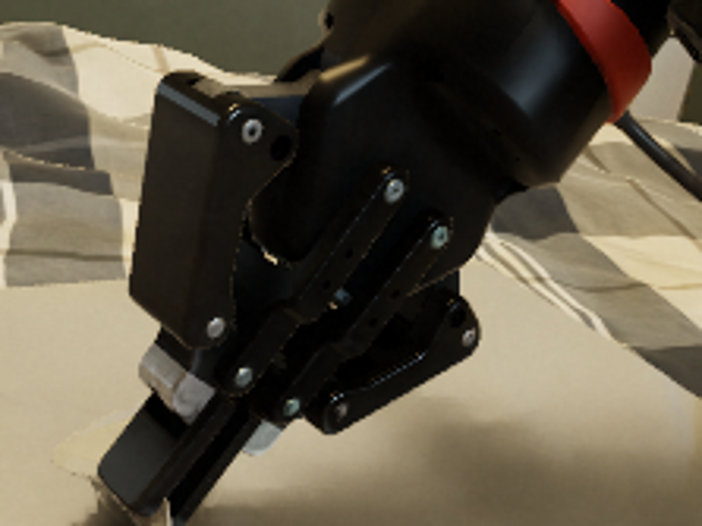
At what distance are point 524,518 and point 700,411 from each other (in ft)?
0.475

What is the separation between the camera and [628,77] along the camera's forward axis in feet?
0.902

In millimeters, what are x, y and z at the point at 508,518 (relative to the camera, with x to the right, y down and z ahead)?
(53, 88, 388)

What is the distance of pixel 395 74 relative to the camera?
26.4 centimetres

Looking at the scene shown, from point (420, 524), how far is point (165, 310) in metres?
0.141

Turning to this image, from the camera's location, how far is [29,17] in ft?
6.409

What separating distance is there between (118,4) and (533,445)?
171.0 centimetres

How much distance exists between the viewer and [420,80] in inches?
10.53

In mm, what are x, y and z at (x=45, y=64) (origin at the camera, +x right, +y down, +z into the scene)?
(-217, -141, 777)

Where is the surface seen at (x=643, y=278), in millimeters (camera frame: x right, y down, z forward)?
(168, 10, 686)

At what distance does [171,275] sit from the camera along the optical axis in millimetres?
253

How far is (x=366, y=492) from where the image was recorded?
1.196 ft

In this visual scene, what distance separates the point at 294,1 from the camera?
6.850 feet

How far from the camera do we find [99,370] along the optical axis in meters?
0.440

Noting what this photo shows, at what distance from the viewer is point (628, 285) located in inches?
26.35
